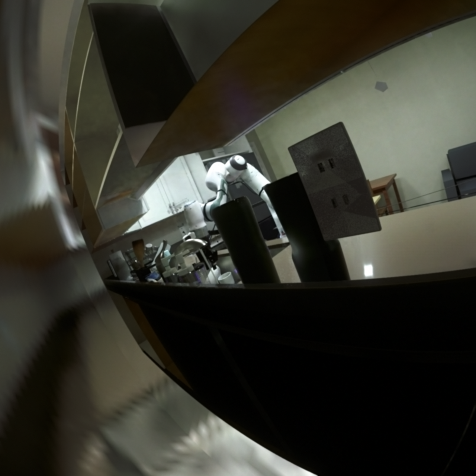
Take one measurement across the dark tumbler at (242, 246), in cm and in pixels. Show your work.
True span ≈ 9.0 cm
Edges: (228, 252), (263, 238)
Span in the image = √((263 − 228)² + (252 − 238)²) = 38 px
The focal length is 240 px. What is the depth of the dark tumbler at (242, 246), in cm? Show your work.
Depth = focal length × true span ÷ span in the image = 240 × 9.0 ÷ 38 = 56.8 cm
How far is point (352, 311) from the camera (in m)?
0.275
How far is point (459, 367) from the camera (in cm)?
19.0
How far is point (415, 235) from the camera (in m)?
0.513
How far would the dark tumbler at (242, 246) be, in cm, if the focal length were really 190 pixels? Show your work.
Depth = focal length × true span ÷ span in the image = 190 × 9.0 ÷ 38 = 45.0 cm
